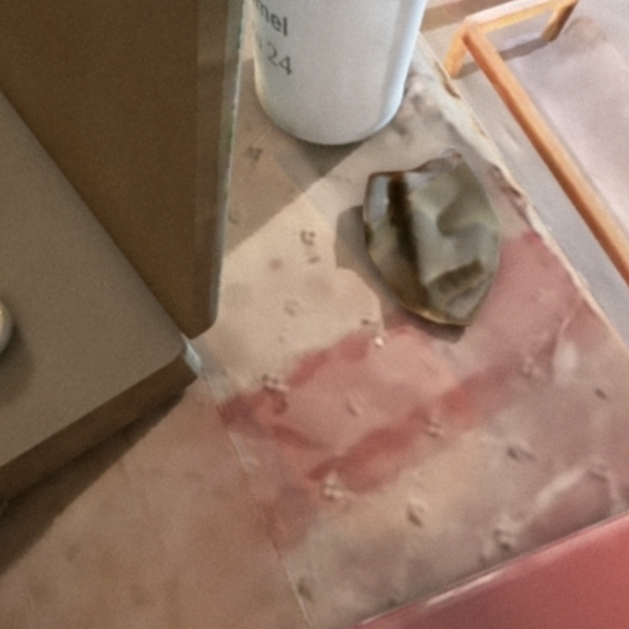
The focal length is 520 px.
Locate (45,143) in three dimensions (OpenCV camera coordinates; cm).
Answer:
(-14.1, -8.9, 28.2)

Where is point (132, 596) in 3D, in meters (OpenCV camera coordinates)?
(-0.099, 0.154, 0.278)

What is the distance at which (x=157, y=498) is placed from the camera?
29.6cm

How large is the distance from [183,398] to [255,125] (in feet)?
0.66

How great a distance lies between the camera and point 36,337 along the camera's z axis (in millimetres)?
256

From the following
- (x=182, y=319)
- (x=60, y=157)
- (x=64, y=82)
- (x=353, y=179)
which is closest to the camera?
(x=64, y=82)

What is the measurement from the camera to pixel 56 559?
0.28 meters

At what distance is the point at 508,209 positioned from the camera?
0.37 m

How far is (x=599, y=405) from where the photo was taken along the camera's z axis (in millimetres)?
324

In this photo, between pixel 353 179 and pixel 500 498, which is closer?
pixel 500 498

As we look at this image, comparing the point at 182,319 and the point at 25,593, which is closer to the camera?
the point at 182,319

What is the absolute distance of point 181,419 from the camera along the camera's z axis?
1.019 feet

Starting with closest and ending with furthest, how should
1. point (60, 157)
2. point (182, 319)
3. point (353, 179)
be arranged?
point (182, 319) → point (60, 157) → point (353, 179)

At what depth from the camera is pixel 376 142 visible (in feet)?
1.25

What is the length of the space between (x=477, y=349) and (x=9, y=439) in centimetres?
26.4

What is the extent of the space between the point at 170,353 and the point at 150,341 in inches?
0.46

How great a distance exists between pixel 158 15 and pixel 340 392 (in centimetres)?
23.0

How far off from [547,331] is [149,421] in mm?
258

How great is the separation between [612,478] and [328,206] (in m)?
0.25

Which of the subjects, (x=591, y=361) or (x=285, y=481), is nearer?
(x=285, y=481)

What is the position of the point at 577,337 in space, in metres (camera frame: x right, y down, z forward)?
(0.173, 0.016, 0.339)

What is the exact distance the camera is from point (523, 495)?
30.4 cm

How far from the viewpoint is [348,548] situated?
0.29 metres
